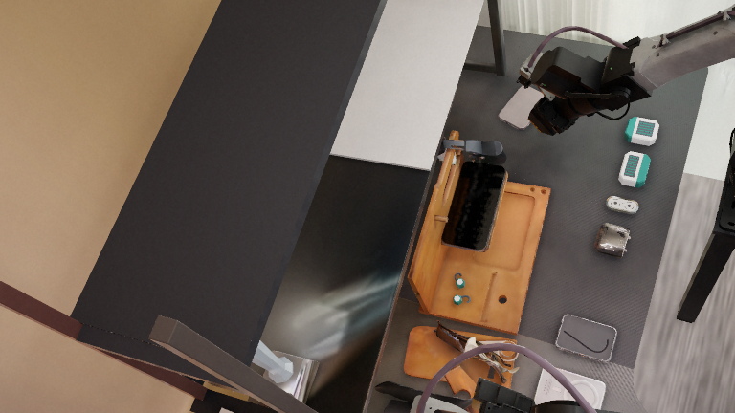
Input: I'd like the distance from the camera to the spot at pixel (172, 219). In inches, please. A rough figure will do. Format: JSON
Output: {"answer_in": 31}
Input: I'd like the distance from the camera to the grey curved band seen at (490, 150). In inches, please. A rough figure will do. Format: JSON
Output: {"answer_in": 48}
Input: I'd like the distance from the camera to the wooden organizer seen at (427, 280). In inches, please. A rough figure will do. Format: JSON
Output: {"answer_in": 48}
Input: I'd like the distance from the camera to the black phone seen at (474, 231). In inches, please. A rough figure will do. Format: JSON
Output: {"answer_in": 49}
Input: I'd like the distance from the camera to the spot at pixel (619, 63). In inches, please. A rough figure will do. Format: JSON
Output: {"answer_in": 42}
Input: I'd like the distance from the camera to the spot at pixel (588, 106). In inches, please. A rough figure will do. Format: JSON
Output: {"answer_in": 45}
